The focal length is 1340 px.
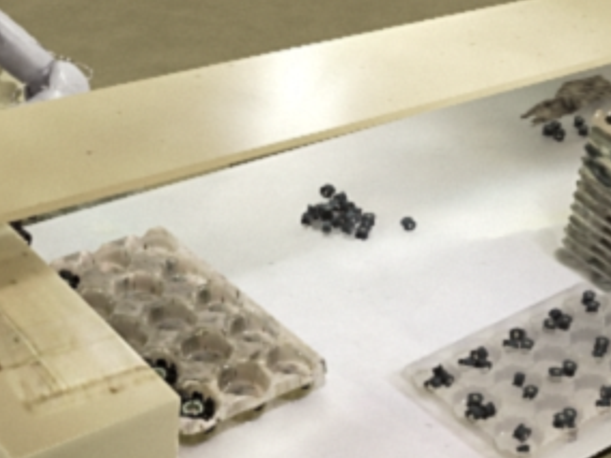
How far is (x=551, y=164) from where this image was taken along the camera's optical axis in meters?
3.604

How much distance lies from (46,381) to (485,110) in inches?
82.08

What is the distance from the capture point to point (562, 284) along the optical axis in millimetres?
3112

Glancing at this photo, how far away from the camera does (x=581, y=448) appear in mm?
2620

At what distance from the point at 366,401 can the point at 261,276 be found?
47.2 centimetres

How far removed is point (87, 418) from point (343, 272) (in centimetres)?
117.9

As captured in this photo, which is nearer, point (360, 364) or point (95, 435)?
point (95, 435)

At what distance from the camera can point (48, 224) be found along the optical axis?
313.4 centimetres

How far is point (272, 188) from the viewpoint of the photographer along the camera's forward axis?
336.2 cm

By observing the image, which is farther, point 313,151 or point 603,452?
point 313,151

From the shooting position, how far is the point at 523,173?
354.9cm

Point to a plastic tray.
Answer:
(164, 315)

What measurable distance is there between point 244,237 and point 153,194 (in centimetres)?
27.2

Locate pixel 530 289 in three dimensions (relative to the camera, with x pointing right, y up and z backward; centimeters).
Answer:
(52.2, -13.9, -308.5)

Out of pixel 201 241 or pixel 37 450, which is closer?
pixel 37 450

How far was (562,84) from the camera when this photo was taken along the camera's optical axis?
4.031 meters

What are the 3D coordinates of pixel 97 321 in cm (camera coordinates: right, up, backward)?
(-32.9, -14.8, -217.9)

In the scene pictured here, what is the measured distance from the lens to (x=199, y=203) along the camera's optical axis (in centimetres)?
327.1
